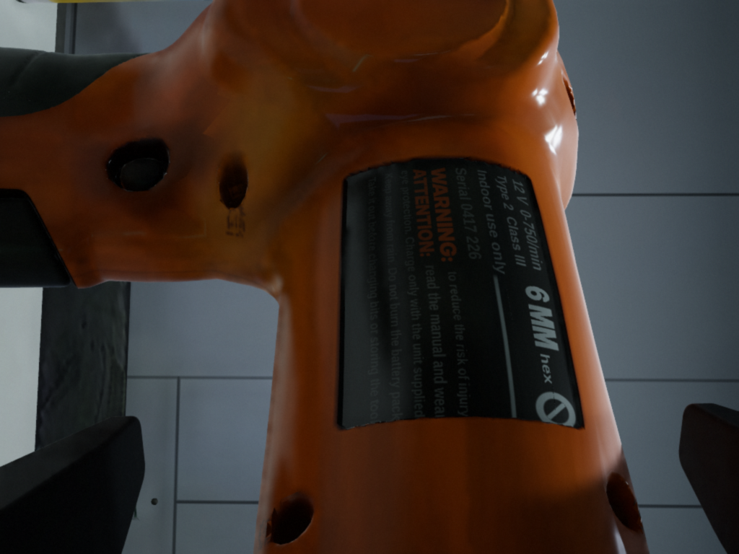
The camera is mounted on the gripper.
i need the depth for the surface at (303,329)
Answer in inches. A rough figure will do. 4 in
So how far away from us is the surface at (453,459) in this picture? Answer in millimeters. 73 mm
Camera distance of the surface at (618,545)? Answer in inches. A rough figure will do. 3 in
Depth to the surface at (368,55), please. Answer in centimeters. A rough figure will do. 10 cm
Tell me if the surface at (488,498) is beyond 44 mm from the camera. yes
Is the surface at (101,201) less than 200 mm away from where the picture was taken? yes
